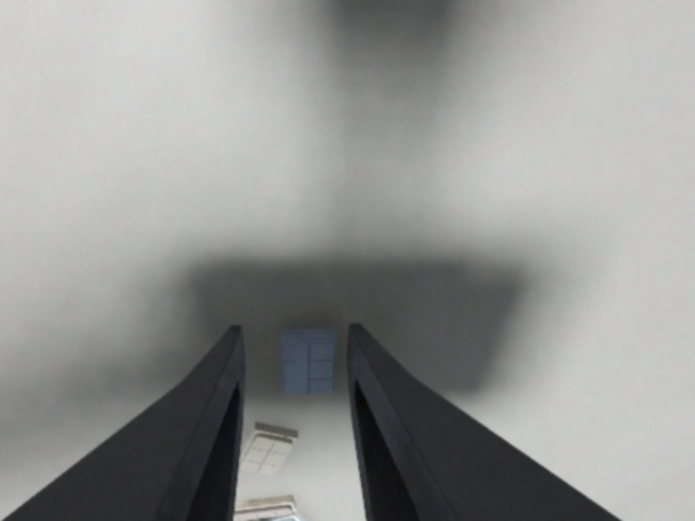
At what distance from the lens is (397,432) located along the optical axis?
0.070 m

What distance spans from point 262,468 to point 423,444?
0.111 metres

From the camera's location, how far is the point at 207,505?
87 millimetres

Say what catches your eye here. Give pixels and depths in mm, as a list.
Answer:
- blue-grey plate (305, 351): 121 mm
- small beige-grey plate (269, 454): 146 mm

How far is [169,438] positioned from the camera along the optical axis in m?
0.060

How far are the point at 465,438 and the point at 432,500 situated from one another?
1.2 centimetres

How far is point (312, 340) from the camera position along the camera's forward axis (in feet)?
0.395

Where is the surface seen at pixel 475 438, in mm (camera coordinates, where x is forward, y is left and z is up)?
(64, -18, -27)

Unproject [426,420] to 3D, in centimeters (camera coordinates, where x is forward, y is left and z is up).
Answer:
(6.8, -1.2, -2.6)

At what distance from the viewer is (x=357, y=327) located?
0.361 feet

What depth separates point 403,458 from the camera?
0.067 metres

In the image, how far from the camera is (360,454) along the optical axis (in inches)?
3.97

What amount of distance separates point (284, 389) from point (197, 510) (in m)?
0.048

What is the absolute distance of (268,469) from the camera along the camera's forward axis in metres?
0.152
